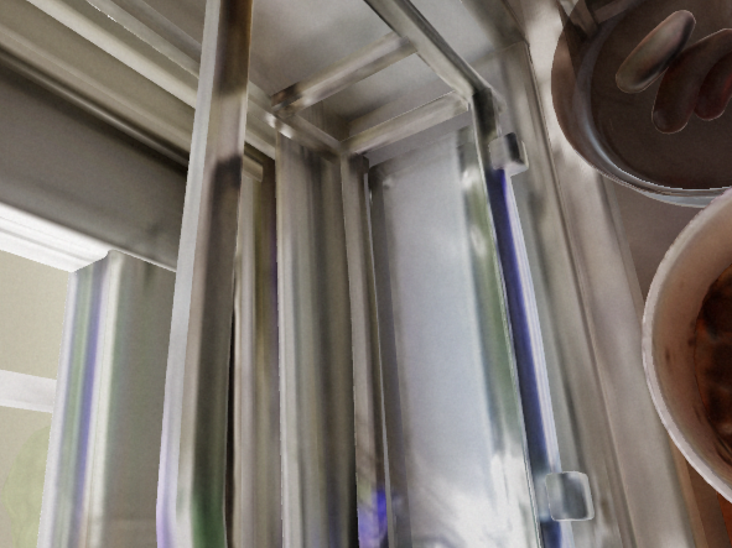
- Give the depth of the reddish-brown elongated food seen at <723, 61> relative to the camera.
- 0.256 meters
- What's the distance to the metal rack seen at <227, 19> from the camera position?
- 0.145 meters
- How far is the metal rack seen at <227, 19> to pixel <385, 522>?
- 0.183 meters
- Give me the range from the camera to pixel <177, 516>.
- 0.101 meters
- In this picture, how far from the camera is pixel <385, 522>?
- 0.243 meters
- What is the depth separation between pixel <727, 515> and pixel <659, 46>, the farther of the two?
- 0.045 meters
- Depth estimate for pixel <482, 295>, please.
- 0.267 meters
